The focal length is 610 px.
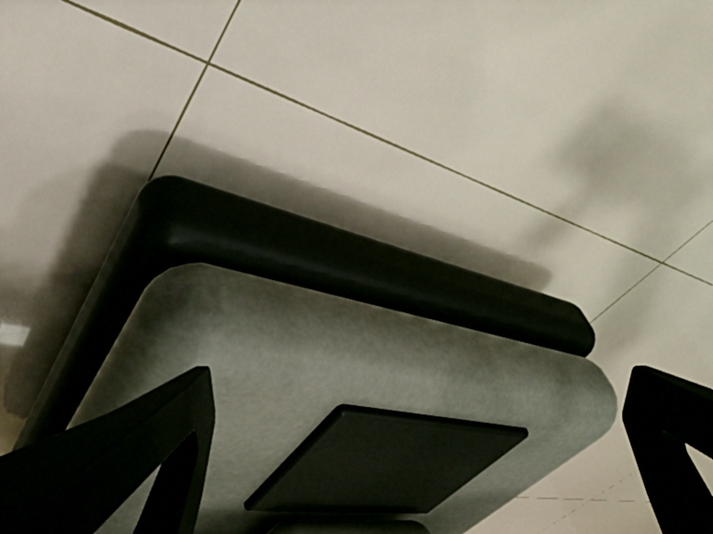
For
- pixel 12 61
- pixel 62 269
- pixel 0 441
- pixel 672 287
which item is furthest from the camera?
pixel 672 287

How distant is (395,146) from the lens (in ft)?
1.72

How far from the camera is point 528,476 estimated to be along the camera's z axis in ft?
2.02

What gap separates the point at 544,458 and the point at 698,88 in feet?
1.23

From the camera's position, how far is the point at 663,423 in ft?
0.38

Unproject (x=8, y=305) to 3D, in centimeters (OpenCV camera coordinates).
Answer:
(-30.8, 3.4, 54.4)

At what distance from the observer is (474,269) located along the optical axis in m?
0.68

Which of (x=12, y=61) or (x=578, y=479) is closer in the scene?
(x=12, y=61)

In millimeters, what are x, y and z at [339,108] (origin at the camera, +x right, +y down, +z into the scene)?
(-14, -125, 483)

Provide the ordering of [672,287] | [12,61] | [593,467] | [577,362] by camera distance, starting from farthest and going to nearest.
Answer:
1. [593,467]
2. [672,287]
3. [577,362]
4. [12,61]

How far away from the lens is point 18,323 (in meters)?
0.56

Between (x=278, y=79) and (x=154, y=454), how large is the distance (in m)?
0.39

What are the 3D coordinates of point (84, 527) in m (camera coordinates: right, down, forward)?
(-0.033, 0.032, 0.075)

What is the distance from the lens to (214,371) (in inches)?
14.33

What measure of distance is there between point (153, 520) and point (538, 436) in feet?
1.61

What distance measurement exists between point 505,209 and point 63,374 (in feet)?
1.40

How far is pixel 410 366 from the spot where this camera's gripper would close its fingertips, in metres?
0.31

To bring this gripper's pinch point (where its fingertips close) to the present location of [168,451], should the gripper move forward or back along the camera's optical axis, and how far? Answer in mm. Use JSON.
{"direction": "back", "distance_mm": 30}

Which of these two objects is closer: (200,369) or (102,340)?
(200,369)

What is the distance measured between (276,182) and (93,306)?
6.89 inches

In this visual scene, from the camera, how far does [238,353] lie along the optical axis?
36.8 centimetres

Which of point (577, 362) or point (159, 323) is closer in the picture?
point (159, 323)

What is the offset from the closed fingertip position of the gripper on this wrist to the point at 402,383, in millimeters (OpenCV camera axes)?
(19, 56, 305)

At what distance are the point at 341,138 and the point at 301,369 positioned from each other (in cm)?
20.6

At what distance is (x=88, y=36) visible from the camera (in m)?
0.40

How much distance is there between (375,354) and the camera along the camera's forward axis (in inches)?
16.76

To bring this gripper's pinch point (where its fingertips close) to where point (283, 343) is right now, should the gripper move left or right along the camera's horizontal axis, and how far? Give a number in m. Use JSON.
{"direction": "left", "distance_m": 0.059}
